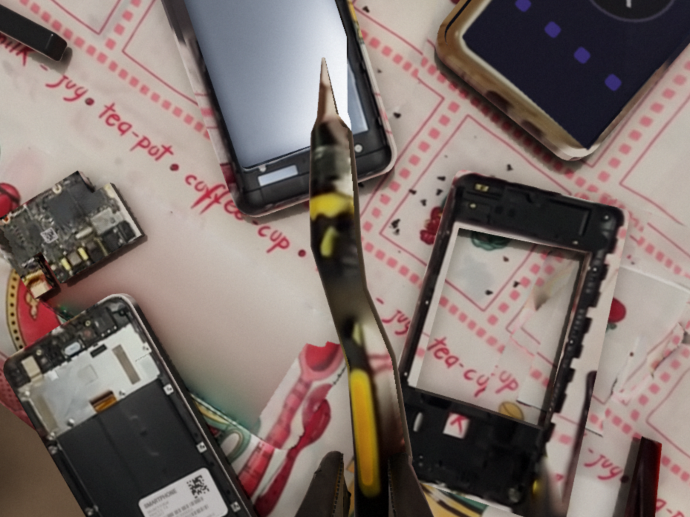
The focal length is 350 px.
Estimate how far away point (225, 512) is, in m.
0.169
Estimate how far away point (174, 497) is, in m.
0.170
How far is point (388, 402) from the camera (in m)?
0.087
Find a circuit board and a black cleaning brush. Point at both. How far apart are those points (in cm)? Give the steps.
Circuit board: pixel (73, 233), depth: about 16.8 cm
Black cleaning brush: pixel (48, 45), depth: about 15.9 cm
Gap in the image plane: about 8.5 cm
Depth gap = 16.8 - 15.9 = 0.9 cm
Total distance = sqrt(gap in the image plane^2 + depth gap^2) = sqrt(8.5^2 + 0.9^2) = 8.5 cm
